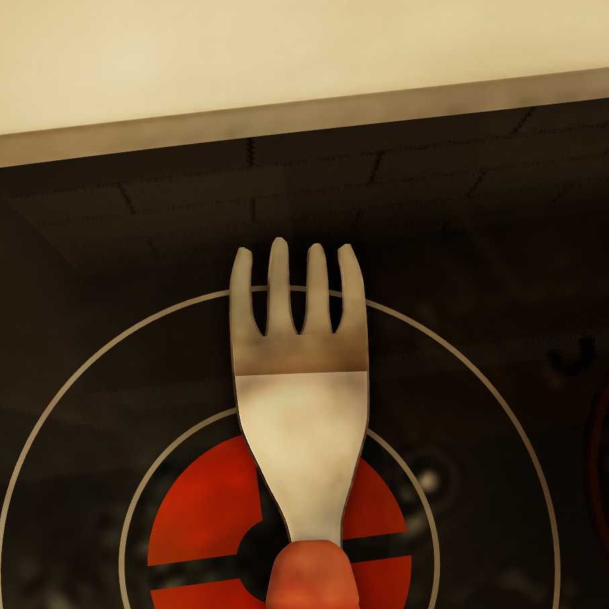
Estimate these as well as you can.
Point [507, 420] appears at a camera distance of seventeen centimetres.
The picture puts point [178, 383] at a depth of seventeen centimetres.
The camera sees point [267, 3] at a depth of nineteen centimetres.
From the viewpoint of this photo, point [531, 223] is eighteen centimetres away.
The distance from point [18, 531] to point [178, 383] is four centimetres.
